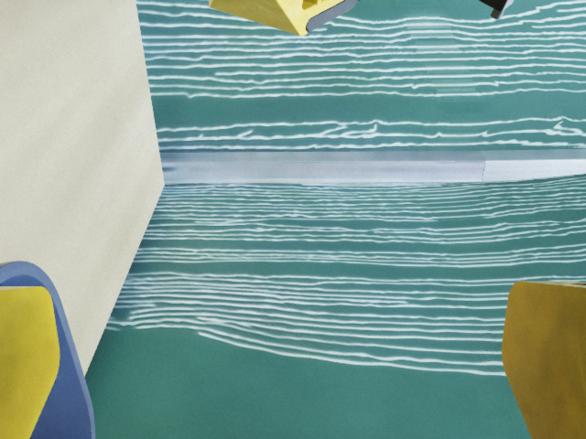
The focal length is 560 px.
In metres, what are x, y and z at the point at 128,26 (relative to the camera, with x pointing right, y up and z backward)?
(-0.178, 0.210, -0.607)

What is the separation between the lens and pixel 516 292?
8.4cm

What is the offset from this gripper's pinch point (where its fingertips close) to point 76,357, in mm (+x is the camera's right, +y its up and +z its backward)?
(-108, -53, -197)

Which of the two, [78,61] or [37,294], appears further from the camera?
[78,61]

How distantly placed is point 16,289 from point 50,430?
10.33 inches

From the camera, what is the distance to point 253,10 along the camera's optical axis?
177 millimetres

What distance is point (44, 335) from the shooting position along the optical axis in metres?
0.084

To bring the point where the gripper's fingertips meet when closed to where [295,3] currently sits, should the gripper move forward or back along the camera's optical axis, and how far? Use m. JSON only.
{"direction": "forward", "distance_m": 0.085}

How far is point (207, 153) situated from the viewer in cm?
81.3

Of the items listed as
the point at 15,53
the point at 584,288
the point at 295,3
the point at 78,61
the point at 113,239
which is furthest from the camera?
the point at 113,239

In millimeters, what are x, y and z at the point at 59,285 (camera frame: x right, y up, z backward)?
(-176, -50, -422)

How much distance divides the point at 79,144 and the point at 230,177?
0.347 m

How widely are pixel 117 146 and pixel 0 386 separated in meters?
0.519

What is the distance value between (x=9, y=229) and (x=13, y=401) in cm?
30.9

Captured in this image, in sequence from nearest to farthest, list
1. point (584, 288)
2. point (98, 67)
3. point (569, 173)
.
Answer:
point (584, 288)
point (98, 67)
point (569, 173)

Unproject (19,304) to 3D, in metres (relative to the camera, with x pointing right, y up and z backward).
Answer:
(-0.037, -0.012, -0.077)

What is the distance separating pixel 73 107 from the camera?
17.86 inches

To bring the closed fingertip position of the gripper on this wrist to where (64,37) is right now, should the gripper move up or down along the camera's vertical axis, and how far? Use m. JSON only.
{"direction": "up", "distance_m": 0.159}

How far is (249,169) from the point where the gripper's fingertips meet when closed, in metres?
0.712

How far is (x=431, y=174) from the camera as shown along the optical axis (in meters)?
0.786

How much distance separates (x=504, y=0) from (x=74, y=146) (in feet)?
1.169

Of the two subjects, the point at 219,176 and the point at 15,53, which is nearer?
the point at 15,53

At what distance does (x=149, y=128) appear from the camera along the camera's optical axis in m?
0.687

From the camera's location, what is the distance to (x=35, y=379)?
0.081 m

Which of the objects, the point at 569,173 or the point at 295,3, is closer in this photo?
the point at 295,3

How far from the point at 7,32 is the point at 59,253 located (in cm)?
16.0

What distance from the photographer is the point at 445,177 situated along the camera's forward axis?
0.788 m
